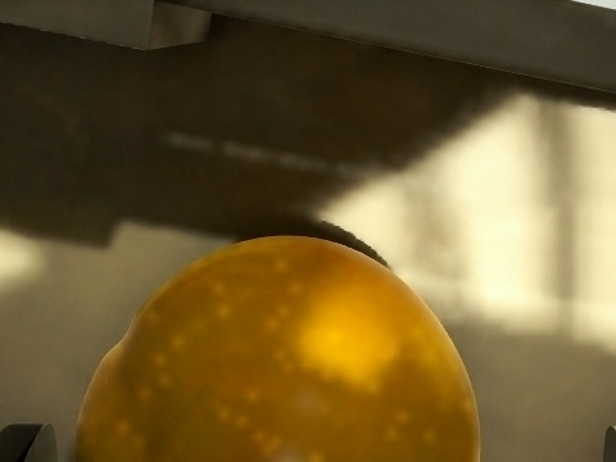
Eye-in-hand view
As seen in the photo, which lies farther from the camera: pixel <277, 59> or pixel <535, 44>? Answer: Pixel <277, 59>.
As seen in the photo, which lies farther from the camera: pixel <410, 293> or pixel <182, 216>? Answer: Pixel <182, 216>.
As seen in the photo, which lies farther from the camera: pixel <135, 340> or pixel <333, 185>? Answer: Pixel <333, 185>.
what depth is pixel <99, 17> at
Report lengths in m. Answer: The camera is 0.084 m from pixel <99, 17>.
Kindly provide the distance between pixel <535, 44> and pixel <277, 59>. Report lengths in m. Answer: Around 0.057 m.
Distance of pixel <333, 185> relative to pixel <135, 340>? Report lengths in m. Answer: They're about 0.050 m apart.
